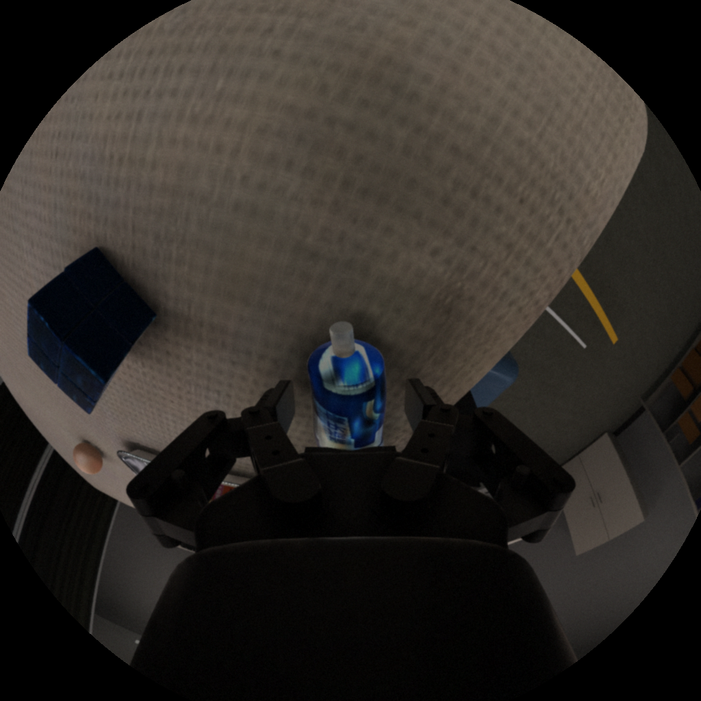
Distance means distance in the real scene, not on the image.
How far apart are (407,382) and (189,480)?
11.8cm

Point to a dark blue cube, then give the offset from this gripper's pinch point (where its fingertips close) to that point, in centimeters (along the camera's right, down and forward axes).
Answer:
[66,316], offset (-13.2, -4.2, -8.1)

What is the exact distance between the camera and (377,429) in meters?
0.152

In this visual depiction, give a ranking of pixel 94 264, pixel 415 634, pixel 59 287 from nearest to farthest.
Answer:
pixel 415 634 < pixel 59 287 < pixel 94 264

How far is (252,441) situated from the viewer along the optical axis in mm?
77

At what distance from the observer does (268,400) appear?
0.393 feet

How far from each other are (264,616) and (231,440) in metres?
0.096

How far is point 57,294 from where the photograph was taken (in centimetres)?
6.8

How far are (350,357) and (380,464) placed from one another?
5.6cm

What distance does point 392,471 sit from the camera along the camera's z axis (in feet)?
0.200

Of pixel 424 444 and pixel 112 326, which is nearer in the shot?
pixel 424 444

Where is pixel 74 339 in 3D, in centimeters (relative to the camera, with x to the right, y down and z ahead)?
(-12.6, -0.5, 7.4)

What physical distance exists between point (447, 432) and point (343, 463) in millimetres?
35

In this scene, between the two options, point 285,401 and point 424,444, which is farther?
point 285,401

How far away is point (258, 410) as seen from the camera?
105mm

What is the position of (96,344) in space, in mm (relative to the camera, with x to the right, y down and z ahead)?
(-120, -3, 85)

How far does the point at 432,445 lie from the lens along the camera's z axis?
74mm

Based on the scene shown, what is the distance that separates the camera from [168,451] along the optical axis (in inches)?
2.88
